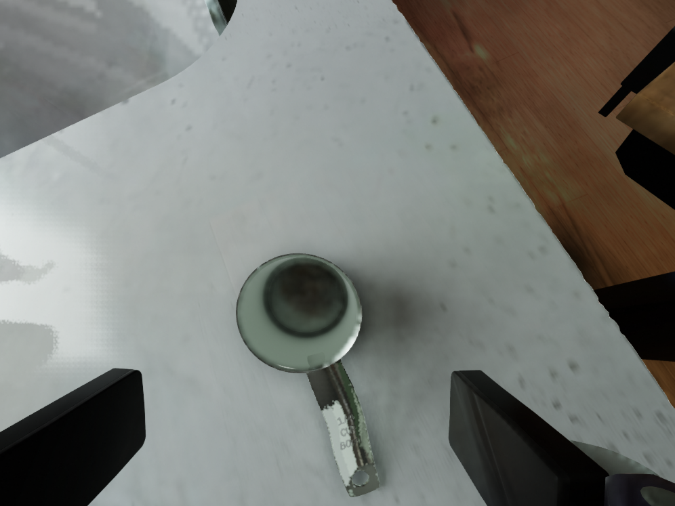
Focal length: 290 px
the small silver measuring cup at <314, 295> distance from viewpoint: 15.8 centimeters.
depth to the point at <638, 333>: 53.3 centimeters.
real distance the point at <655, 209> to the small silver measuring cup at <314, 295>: 143.6 centimeters.
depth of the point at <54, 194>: 22.2 centimeters.
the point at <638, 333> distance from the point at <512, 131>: 94.2 centimeters.
